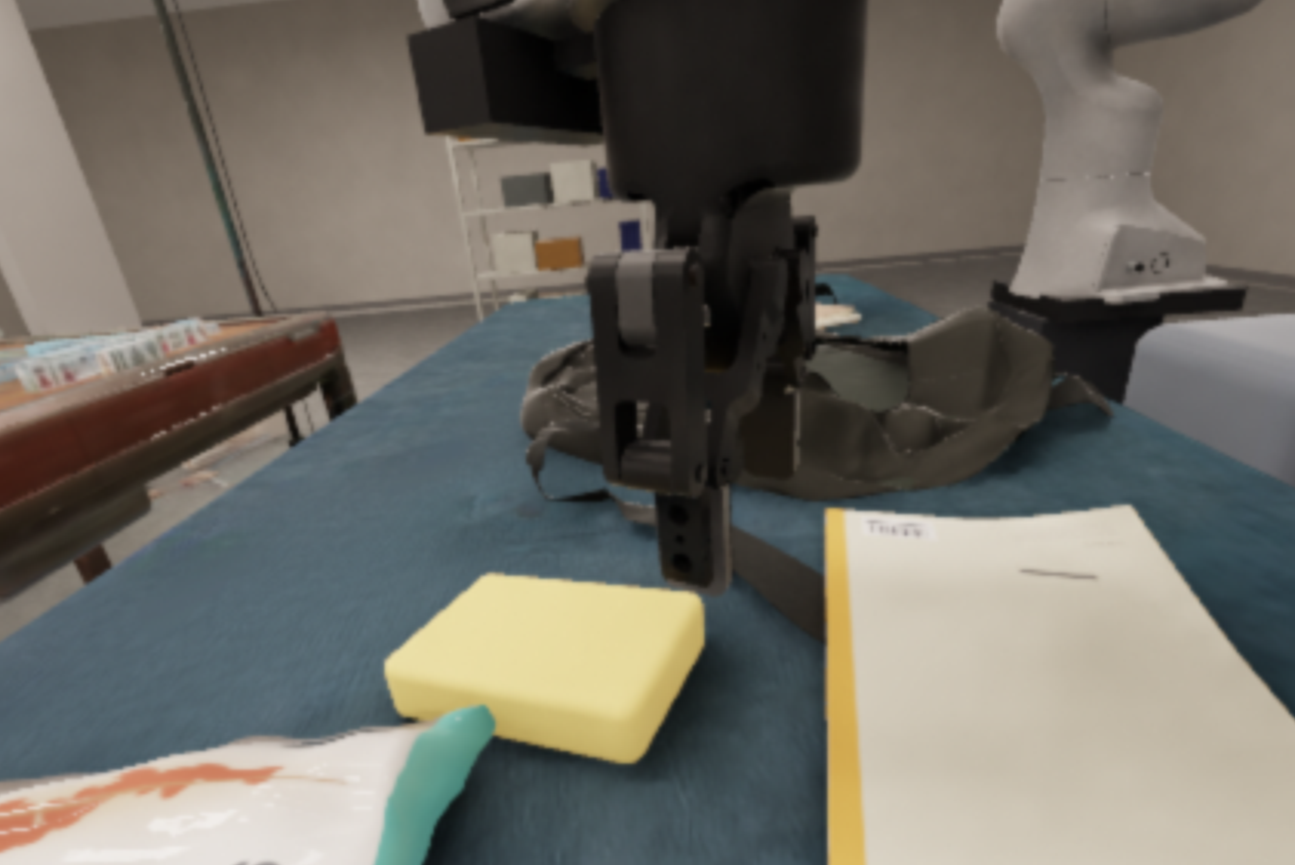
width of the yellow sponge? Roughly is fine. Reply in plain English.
I'd estimate 7 cm.
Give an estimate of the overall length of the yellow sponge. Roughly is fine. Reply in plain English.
Best guess, 11 cm.
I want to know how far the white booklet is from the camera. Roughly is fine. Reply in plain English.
Depth: 21 cm.
